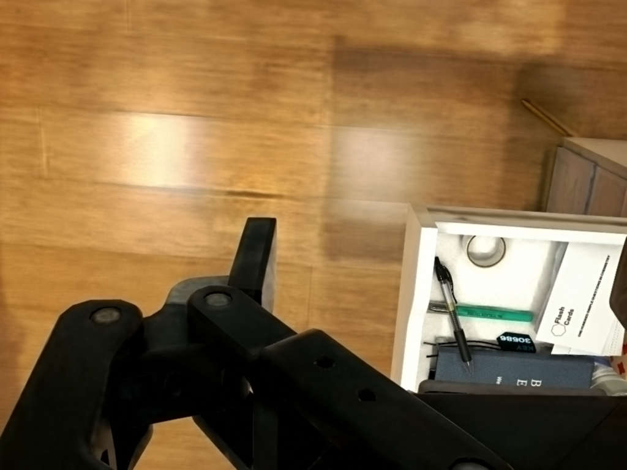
Prompt: What's the distance to the green craft knife at [485, 313] from the camera position (cm)? Digits only.
Response: 73.5

Prompt: Which one is farther, camera-wise: pixel [334, 365] or the black tag at [526, 341]?
Response: black tag at [526, 341]

Prompt: camera distance: the tape roll at [481, 263] less than pixel [486, 185]? (yes/no)
Response: Yes

Prompt: How do the black pen at [463, 346] and pixel [227, 427] compare, which is closer to the camera?
Response: pixel [227, 427]

Prompt: Identify the one closer to the camera: pixel [221, 382] or pixel [139, 279].
Response: pixel [221, 382]

Prompt: Let me check the distance from the tape roll at [481, 263] to pixel [349, 105]. Report lengths in cm. Digits only.
Response: 53.2

Prompt: What is the distance between the camera and pixel [205, 207] (cm)? Digits only.
Response: 122.1

